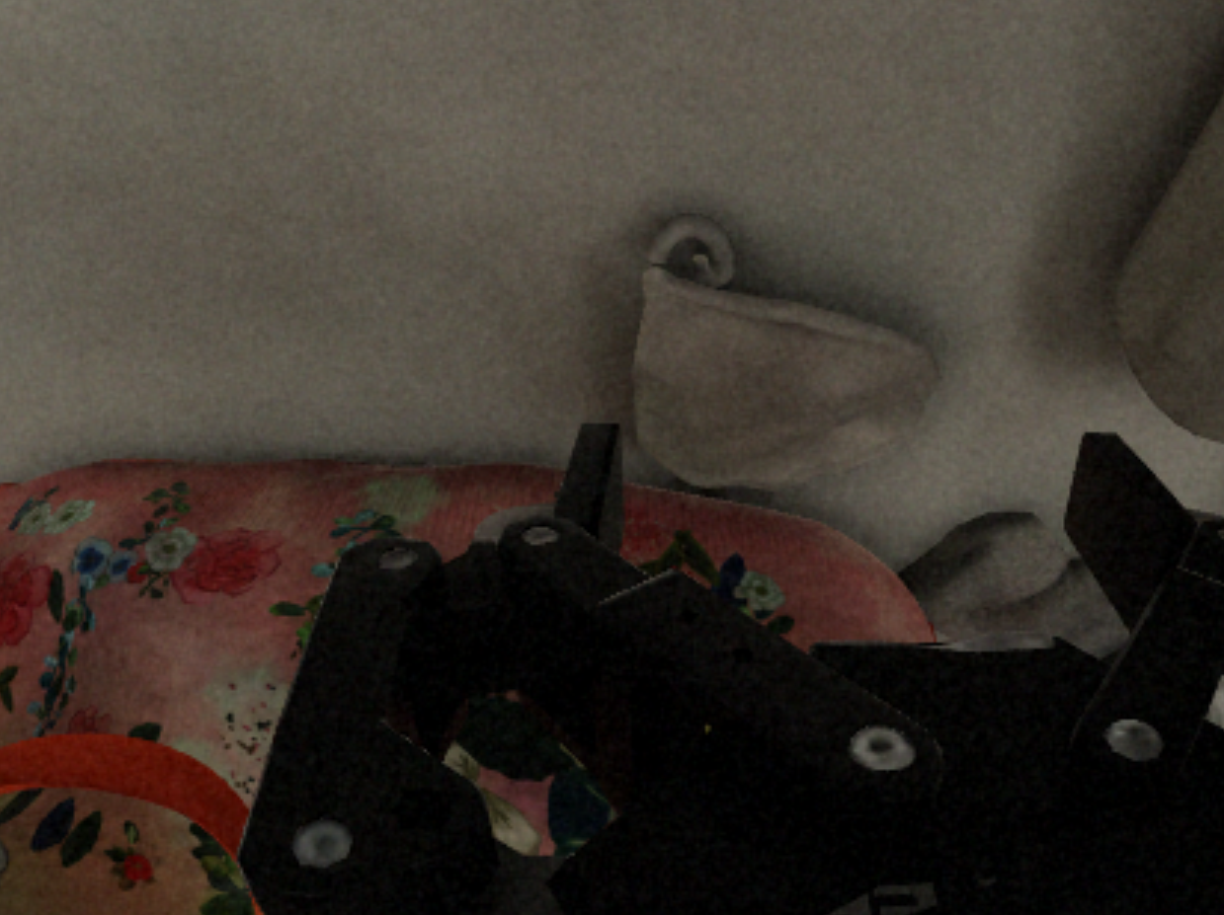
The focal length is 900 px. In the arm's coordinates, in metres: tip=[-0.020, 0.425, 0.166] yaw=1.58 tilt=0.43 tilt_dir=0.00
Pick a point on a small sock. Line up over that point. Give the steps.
Small sock: at (754, 359)
Spot straight below the gripper: (820, 237)
Error right in the picture ~ -0.016 m
Error up in the picture ~ -0.023 m
Picture right, in the arm's axes = (cos(yaw), sin(yaw)) = (cos(1.58), sin(1.58)) = (-0.009, 1.000)
Picture up, in the arm's axes = (-sin(yaw), cos(yaw)) = (-1.000, -0.009)
Move = error right * picture right + error up * picture up = -0.016 * (-0.009, 1.000) + (-0.023) * (-1.000, -0.009) = (0.023, -0.016) m
Target = tip + move = (-0.020, 0.425) + (0.023, -0.016) = (0.003, 0.409) m
Length of the move = sqrt(0.023**2 + (-0.016)**2) = 0.028 m
Lined up already (within 0.02 m)? 0.028 >= 0.02, so no
